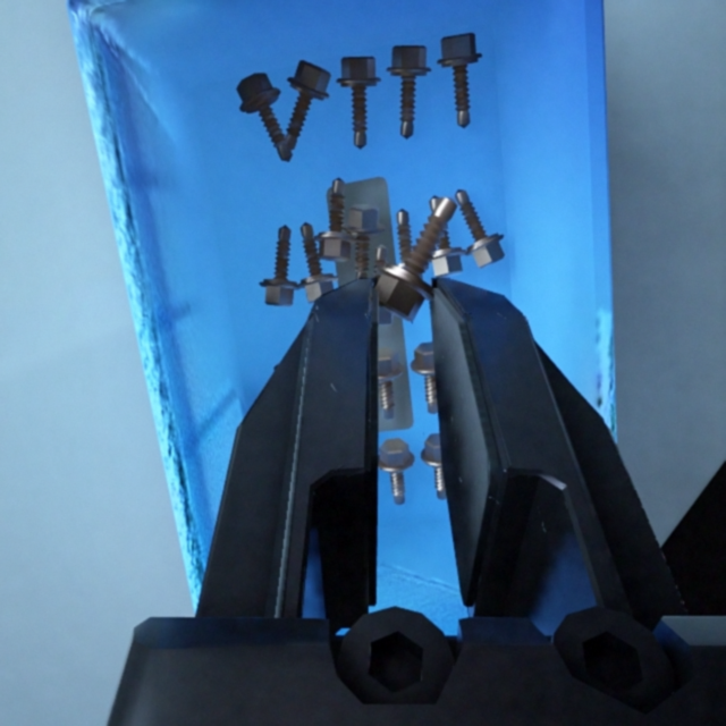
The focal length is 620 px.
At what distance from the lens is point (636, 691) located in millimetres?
27

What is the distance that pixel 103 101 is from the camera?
109mm

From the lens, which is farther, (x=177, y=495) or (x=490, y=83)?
(x=490, y=83)

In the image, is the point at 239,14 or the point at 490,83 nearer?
the point at 239,14

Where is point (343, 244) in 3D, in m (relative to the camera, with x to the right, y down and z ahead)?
(-0.005, -0.030, 0.158)

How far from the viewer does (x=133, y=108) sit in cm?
11.9

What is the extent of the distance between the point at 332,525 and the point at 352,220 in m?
0.110

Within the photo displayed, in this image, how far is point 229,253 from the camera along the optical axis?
0.548ft

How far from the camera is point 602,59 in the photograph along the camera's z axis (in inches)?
4.25

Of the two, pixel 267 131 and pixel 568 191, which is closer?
pixel 568 191

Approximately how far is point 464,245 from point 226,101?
7.2cm

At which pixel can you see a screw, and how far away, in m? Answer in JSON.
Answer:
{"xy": [391, 288], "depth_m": 0.098}

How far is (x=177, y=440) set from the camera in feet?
0.409

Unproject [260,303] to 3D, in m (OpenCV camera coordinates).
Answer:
(-0.028, -0.016, 0.170)

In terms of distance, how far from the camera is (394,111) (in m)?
0.159

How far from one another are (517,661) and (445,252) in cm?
13.7

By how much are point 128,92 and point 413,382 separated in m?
0.101

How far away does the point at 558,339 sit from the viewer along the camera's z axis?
0.455 ft
